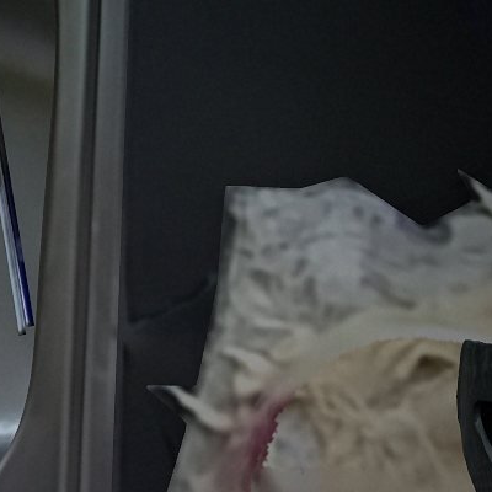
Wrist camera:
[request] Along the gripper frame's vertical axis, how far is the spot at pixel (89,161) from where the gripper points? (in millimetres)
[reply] 31 up
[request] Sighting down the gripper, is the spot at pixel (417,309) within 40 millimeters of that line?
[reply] no
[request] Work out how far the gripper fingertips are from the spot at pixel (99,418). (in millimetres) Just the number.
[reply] 129
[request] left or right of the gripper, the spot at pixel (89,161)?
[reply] left
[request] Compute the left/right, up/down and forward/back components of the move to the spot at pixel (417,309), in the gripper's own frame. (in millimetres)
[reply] 82 right, 23 down and 111 forward
